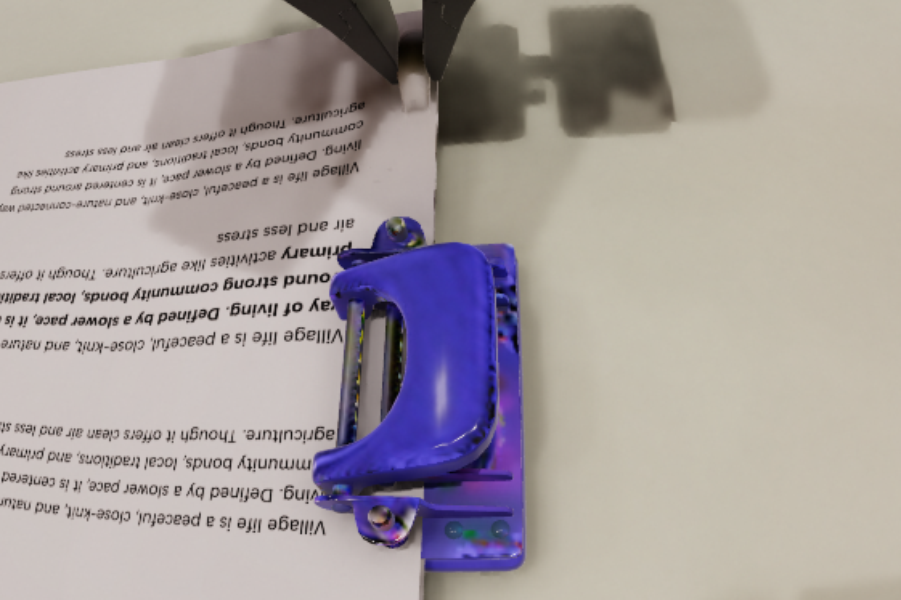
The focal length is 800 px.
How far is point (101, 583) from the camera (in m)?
0.20
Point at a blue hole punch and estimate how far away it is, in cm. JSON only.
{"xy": [472, 472], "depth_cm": 18.8}
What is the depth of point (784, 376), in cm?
20.6
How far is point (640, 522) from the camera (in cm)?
19.1
